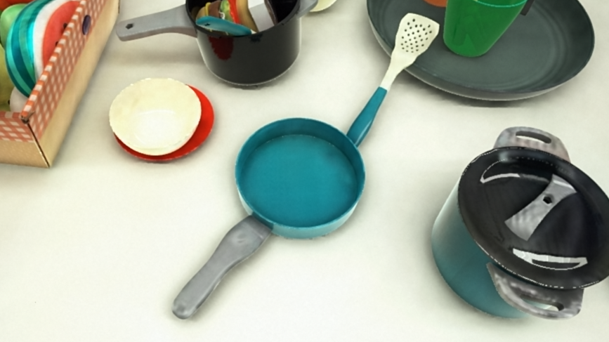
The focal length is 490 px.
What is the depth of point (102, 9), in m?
0.501
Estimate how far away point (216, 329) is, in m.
0.370
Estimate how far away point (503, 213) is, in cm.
33.7
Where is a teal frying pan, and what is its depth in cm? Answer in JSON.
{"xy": [279, 158], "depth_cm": 46.0}
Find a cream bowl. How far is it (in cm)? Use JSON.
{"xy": [151, 114], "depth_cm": 47.9}
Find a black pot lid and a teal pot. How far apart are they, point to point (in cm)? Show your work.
Black pot lid: pixel (521, 193), depth ≈ 34.5 cm
Teal pot: pixel (449, 237), depth ≈ 36.5 cm
Difference across the image ≈ 5.6 cm
Depth difference = 36.5 - 34.5 = 2.0 cm
Total distance = √(difference across the image² + depth difference²) = √(5.6² + 2.0²) = 5.9 cm
